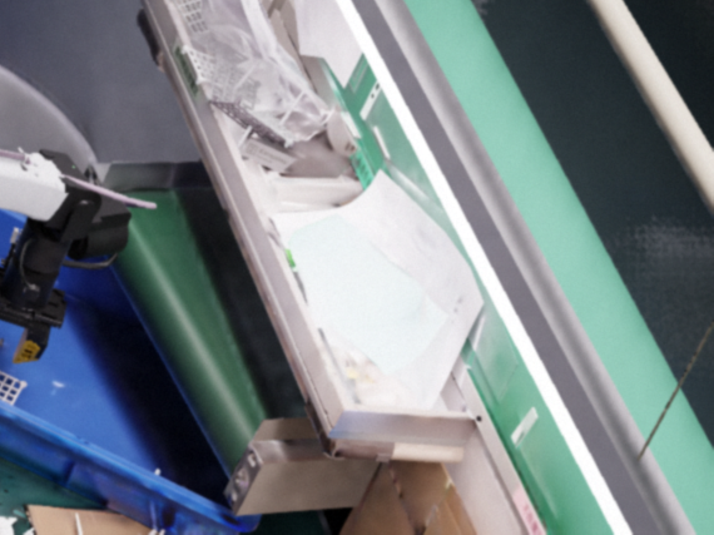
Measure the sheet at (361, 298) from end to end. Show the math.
Physical span ≈ 19.7 cm
Edge pixels: (291, 234), (420, 353)
Span in the image = √((420 - 291)² + (353 - 234)²) = 176 px
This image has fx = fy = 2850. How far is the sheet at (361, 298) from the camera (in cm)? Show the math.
Distance = focal length · physical span / span in the image = 2850 · 19.7 / 176 = 319.0 cm
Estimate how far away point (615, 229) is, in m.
2.827
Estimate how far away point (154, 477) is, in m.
3.212
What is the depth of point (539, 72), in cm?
298.2
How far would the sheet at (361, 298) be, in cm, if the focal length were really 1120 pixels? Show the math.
Distance = focal length · physical span / span in the image = 1120 · 19.7 / 176 = 125.4 cm
